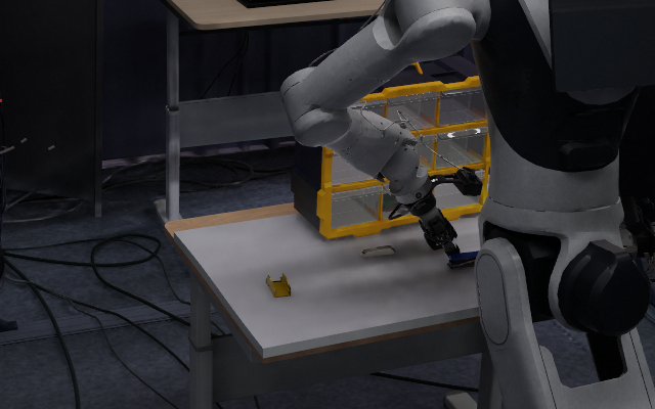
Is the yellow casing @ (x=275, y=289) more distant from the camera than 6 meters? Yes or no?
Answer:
No
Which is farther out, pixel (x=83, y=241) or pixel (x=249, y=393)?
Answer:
Pixel (x=83, y=241)
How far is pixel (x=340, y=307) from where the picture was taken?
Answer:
2.58 meters
